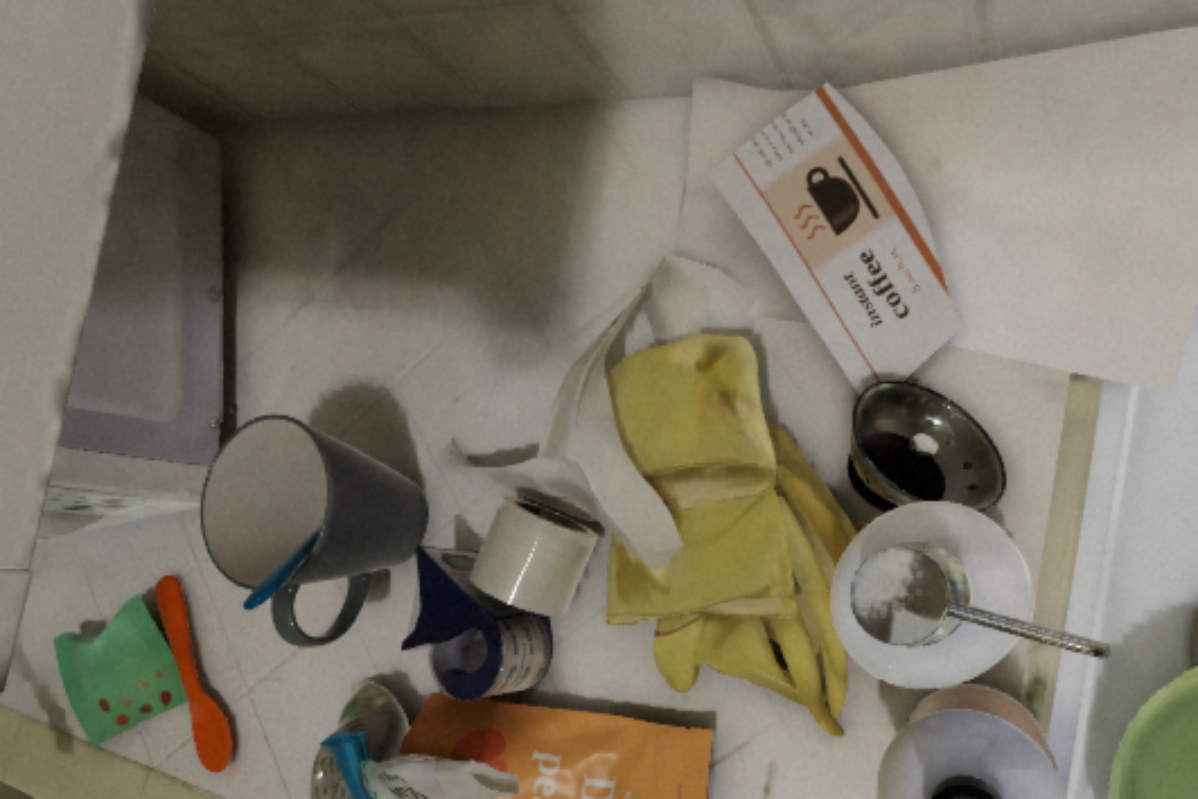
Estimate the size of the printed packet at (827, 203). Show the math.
Real size ≈ 15.6 cm
Edges: (771, 122), (931, 356)
Size in the image = √((931 − 771)² + (356 − 122)²) = 283 px
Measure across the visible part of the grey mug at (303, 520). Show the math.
Real size ≈ 11.2 cm
Edges: (221, 448), (370, 579)
Size in the image = √((370 − 221)² + (579 − 448)²) = 198 px
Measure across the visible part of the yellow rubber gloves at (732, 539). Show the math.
Real size ≈ 17.5 cm
Edges: (732, 336), (732, 677)
Size in the image = 677 − 336 = 341 px
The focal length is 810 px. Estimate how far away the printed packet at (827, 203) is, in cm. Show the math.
Distance from the camera = focal length × real size ÷ size in the image = 810 × 15.6 ÷ 283 = 44.7 cm
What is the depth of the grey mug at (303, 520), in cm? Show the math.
Distance from the camera = focal length × real size ÷ size in the image = 810 × 11.2 ÷ 198 = 45.8 cm
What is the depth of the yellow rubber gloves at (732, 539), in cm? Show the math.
Distance from the camera = focal length × real size ÷ size in the image = 810 × 17.5 ÷ 341 = 41.6 cm
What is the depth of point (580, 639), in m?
0.481
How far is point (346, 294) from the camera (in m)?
0.581
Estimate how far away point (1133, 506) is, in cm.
53.8
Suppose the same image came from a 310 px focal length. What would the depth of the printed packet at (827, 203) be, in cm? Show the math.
Distance from the camera = focal length × real size ÷ size in the image = 310 × 15.6 ÷ 283 = 17.1 cm
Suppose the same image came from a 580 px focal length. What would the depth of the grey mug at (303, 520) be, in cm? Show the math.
Distance from the camera = focal length × real size ÷ size in the image = 580 × 11.2 ÷ 198 = 32.8 cm
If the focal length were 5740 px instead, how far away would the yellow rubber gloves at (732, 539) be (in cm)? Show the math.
Distance from the camera = focal length × real size ÷ size in the image = 5740 × 17.5 ÷ 341 = 294.6 cm
